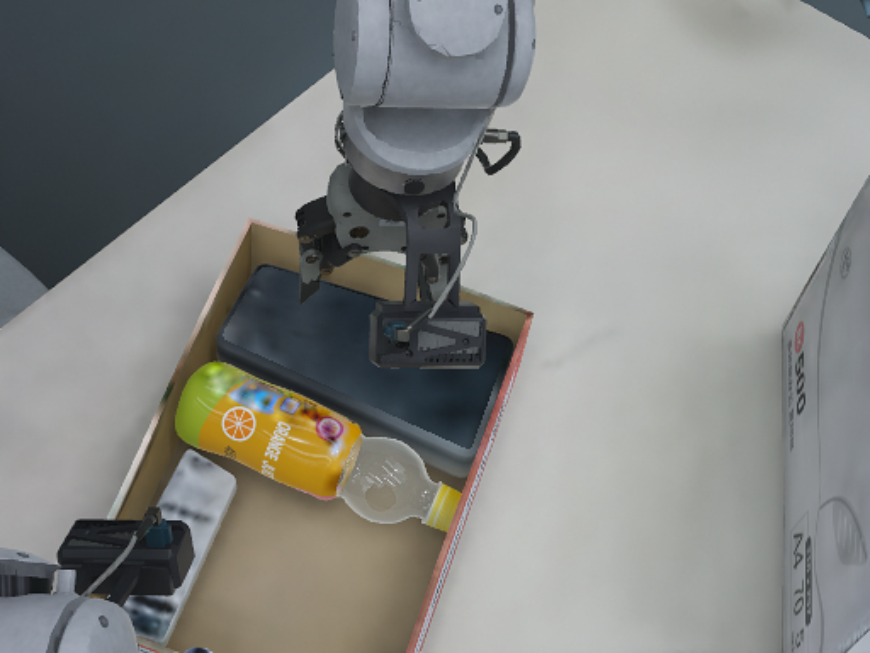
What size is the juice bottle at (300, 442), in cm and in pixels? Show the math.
Actual size: about 19.4 cm
Opposite edges: (181, 392), (433, 499)
Size in pixels = sqrt((433 - 181)^2 + (499 - 392)^2) = 274 px
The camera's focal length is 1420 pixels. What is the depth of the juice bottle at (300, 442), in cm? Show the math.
Depth = focal length * actual size / size in pixels = 1420 * 19.4 / 274 = 100.5 cm
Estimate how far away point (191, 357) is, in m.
1.027
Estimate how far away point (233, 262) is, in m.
1.068
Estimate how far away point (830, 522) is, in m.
0.970
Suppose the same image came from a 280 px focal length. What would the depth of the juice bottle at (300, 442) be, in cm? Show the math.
Depth = focal length * actual size / size in pixels = 280 * 19.4 / 274 = 19.8 cm
